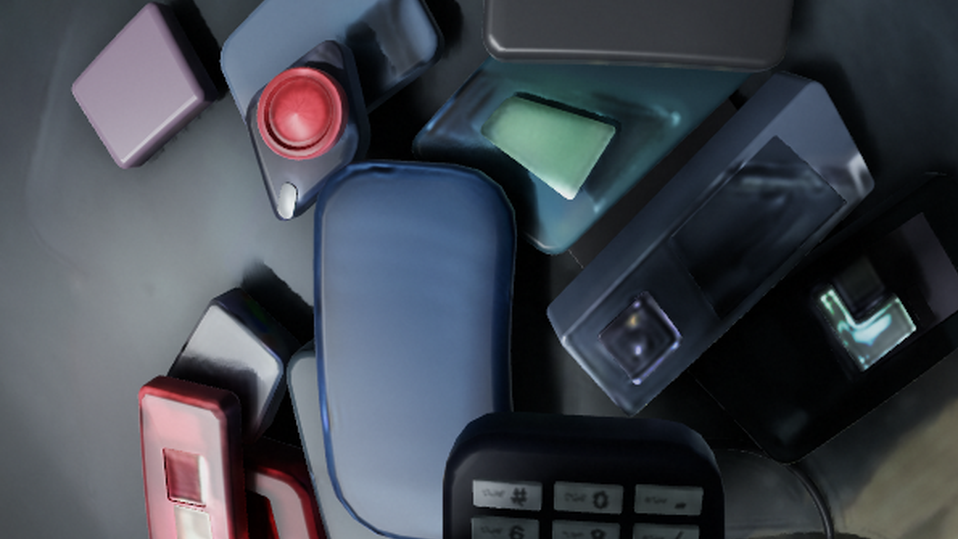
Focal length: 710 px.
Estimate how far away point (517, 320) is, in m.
0.221
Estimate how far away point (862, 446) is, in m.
0.234
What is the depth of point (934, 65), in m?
0.201
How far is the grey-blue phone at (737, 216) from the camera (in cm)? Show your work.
Real size ≈ 10.1 cm
Opposite edges: (584, 369), (840, 114)
Size in pixels = √((840 − 584)² + (369 − 114)²) = 361 px
Depth = focal length × real size ÷ size in pixels = 710 × 10.1 ÷ 361 = 19.9 cm
